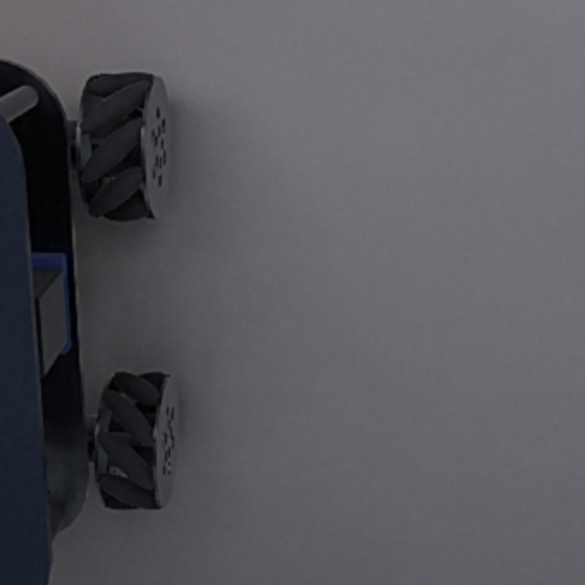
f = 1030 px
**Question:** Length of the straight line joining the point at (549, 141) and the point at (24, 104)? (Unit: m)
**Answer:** It comes to 0.518m.

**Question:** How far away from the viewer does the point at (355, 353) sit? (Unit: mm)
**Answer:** Its depth is about 1139mm.

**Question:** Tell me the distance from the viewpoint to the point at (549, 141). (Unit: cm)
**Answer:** That's 104.3cm.

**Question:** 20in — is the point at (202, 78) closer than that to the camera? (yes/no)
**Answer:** No.

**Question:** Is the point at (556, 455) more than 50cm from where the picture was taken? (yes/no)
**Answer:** Yes.

